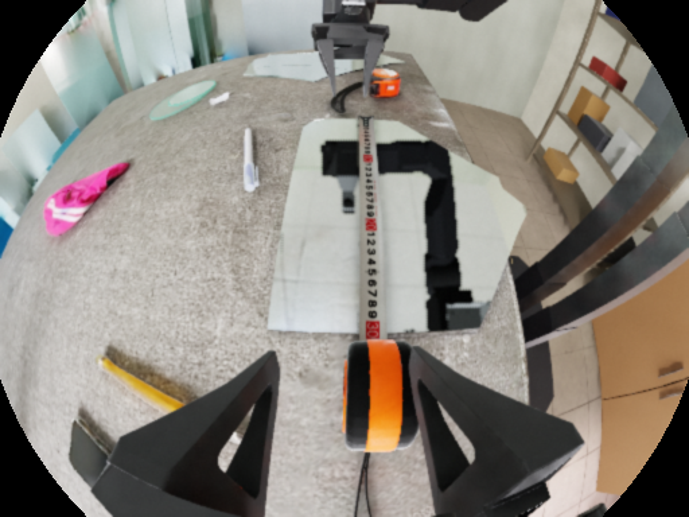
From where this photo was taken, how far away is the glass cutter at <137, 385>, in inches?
Roughly 6 in.
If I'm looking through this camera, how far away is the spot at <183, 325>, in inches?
7 in or so.
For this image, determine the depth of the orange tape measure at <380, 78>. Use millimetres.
Estimated at 348 mm.
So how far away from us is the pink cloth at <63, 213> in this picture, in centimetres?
Roughly 25 cm from the viewpoint.
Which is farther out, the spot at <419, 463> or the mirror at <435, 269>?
I think the mirror at <435, 269>.
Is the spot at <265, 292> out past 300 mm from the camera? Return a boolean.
False
